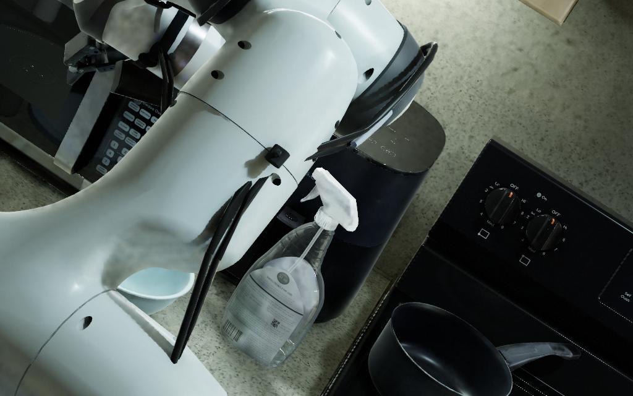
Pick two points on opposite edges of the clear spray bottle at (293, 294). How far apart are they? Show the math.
True size ≈ 11.2 cm
Opposite edges: (251, 266), (319, 312)
Size in pixels = sqrt((319 - 251)^2 + (312 - 266)^2) = 82 px
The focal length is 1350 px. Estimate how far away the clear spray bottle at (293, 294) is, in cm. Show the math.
Depth = focal length * true size / size in pixels = 1350 * 11.2 / 82 = 184.4 cm
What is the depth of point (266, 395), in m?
1.81
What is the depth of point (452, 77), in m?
2.10
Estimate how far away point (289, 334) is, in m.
1.83
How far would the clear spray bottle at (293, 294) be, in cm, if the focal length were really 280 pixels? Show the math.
Depth = focal length * true size / size in pixels = 280 * 11.2 / 82 = 38.2 cm
